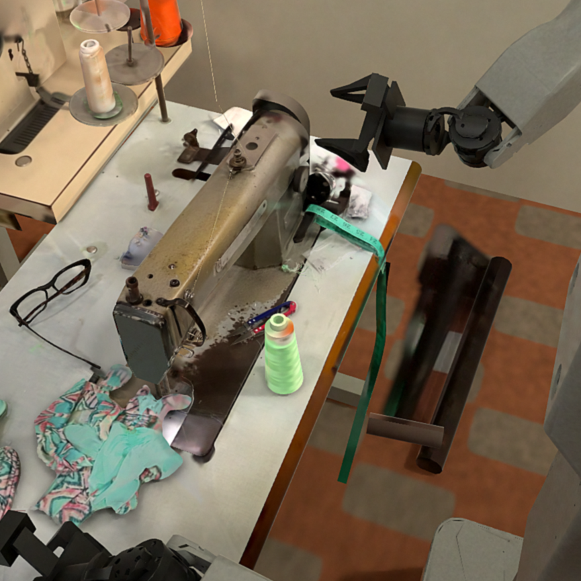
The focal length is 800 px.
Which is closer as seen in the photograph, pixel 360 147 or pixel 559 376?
pixel 559 376

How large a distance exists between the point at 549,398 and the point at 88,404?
0.66 meters

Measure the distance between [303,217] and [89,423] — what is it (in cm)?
47.2

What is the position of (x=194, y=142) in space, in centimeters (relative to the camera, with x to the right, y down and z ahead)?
(-17.6, -27.3, 146.5)

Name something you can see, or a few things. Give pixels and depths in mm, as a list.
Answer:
- beige thread cone [91,49]: 1195 mm
- grey thread stand [125,65]: 1357 mm
- green measuring tape [372,379]: 1551 mm

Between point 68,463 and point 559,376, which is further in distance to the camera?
point 68,463

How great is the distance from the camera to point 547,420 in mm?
663

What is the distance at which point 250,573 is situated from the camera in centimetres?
67.5

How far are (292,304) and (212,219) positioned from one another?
0.24 m

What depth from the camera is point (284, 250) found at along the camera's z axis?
1293 millimetres

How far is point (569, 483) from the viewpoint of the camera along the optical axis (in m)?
0.84

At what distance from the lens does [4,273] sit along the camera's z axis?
2.13m

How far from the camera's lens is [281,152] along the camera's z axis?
1.16 meters

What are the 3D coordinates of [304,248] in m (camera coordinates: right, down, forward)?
(0.023, -0.070, 1.328)

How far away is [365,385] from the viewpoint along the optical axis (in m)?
1.56

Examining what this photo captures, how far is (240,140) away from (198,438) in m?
0.43

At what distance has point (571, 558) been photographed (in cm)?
80.9

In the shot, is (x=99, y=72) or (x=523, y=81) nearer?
(x=523, y=81)
